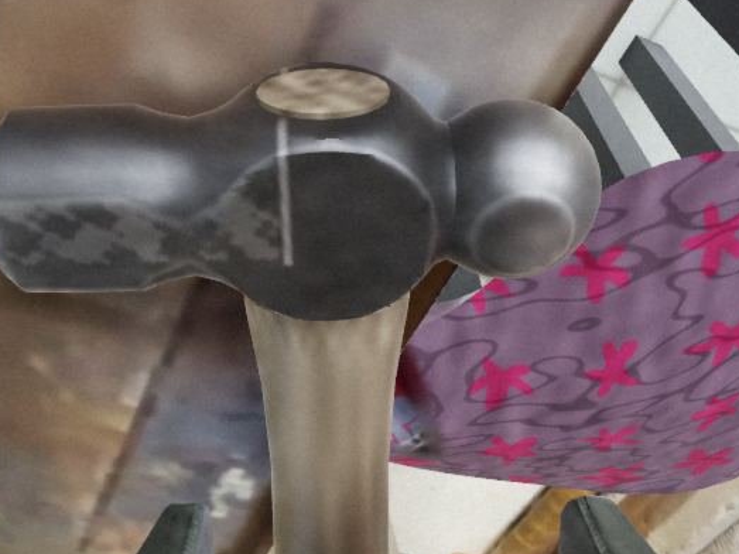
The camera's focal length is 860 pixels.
the spot at pixel (481,467) depth - 683 mm
distance from the ball peen hammer at (338,195) to the spot at pixel (701,272) - 522 mm
the spot at pixel (563,314) → the spot at pixel (481,467) length - 167 mm
the ball peen hammer at (338,195) depth from viewpoint - 88 mm
the spot at pixel (701,272) distance to camera - 564 mm
